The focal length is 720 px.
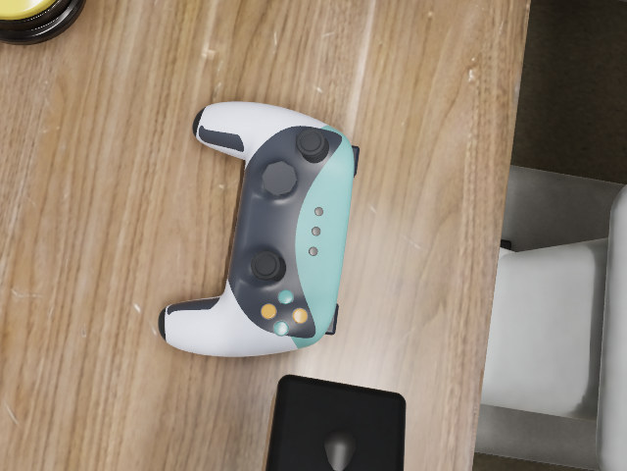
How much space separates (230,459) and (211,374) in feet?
0.174

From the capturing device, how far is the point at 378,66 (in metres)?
0.495

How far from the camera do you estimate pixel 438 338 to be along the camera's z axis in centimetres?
46.5

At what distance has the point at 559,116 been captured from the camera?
1.431m

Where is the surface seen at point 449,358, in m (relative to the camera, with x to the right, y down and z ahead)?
(0.087, 0.079, 0.464)

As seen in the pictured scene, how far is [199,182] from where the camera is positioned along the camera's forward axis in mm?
473

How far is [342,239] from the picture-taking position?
42.9 centimetres

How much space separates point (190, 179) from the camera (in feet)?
1.550

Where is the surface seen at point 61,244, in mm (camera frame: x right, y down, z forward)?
(-160, 6, 460)

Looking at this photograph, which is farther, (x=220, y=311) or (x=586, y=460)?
(x=586, y=460)

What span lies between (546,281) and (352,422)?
0.663 meters

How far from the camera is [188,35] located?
0.489 metres

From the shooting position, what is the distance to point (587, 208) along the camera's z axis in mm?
1189

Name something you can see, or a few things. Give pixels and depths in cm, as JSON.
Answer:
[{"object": "game controller", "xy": [308, 248], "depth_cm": 42.3}]

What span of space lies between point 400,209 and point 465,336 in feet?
0.303

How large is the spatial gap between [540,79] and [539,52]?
2.29 inches

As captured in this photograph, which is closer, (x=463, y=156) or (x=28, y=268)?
(x=28, y=268)

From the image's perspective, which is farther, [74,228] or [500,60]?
[500,60]
